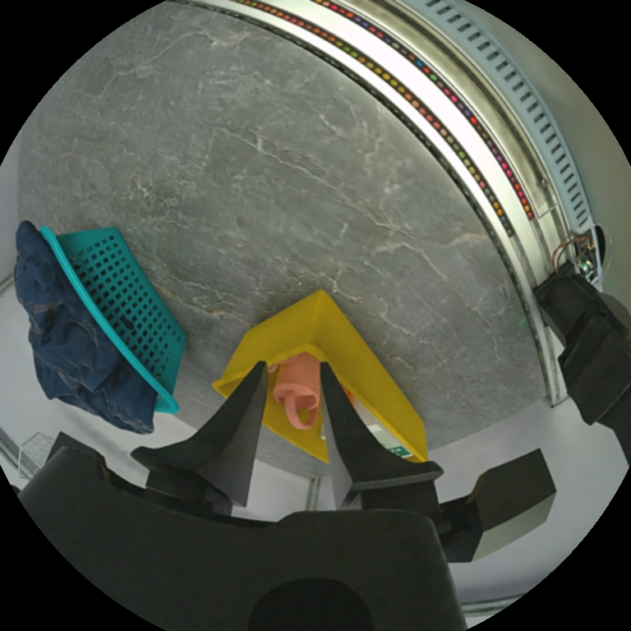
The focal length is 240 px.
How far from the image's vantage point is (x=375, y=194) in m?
0.169

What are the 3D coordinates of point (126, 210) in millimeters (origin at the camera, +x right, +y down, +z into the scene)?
(-218, -121, 199)

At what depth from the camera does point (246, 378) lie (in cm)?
10.7

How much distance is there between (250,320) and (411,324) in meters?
0.177

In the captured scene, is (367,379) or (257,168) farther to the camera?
(367,379)

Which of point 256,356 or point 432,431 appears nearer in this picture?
point 256,356

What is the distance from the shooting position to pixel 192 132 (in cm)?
14.9

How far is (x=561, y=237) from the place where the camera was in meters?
0.152

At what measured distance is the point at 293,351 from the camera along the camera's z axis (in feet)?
0.532

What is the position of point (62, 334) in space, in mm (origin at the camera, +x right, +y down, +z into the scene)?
(-277, 21, 157)

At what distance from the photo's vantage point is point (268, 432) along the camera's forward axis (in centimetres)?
45.0

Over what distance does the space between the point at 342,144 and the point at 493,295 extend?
0.203 m

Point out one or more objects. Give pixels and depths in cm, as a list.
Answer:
- yellow bin [307,318]: 19.4 cm
- turquoise plastic basket [90,242]: 16.6 cm

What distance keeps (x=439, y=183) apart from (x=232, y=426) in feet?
0.683

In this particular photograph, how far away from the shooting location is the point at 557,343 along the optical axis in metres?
0.219

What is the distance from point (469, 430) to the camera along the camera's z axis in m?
0.365

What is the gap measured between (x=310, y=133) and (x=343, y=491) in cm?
21.4
